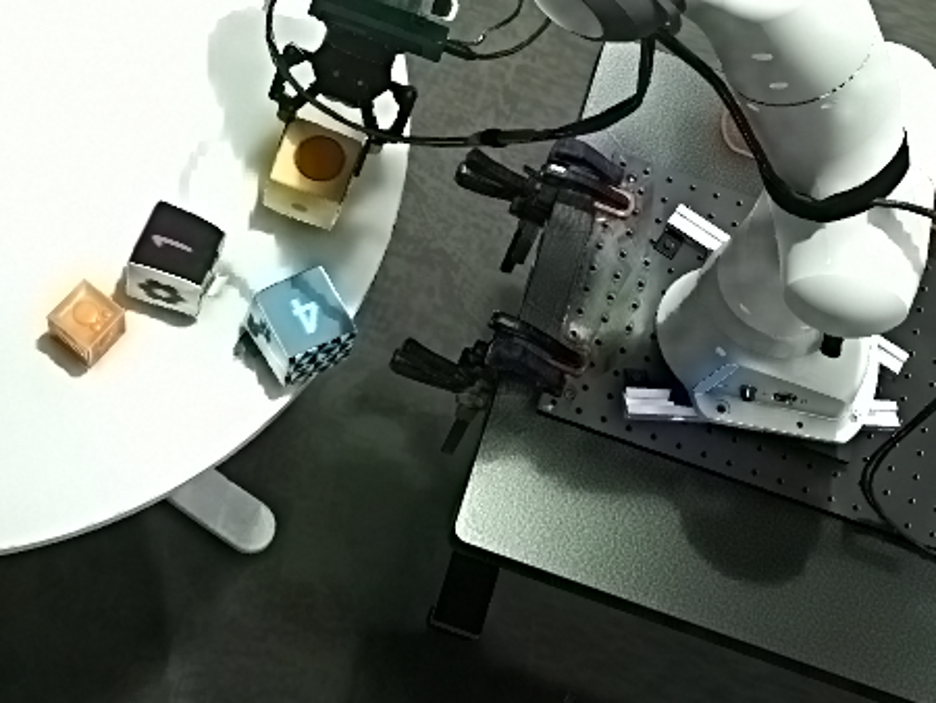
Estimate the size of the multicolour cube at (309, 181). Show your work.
Physical size ~ 9.8 cm
Opposite edges: (296, 218), (328, 129)
Size in the image = sqrt((328 - 296)**2 + (218 - 129)**2) = 95 px
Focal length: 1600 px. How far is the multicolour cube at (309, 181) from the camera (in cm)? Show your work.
Distance = focal length * physical size / size in the image = 1600 * 9.8 / 95 = 165.1 cm
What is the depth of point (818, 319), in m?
1.217
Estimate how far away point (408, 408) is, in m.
2.358
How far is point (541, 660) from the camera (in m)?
2.212
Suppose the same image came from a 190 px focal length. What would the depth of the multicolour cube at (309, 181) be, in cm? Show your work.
Distance = focal length * physical size / size in the image = 190 * 9.8 / 95 = 19.6 cm
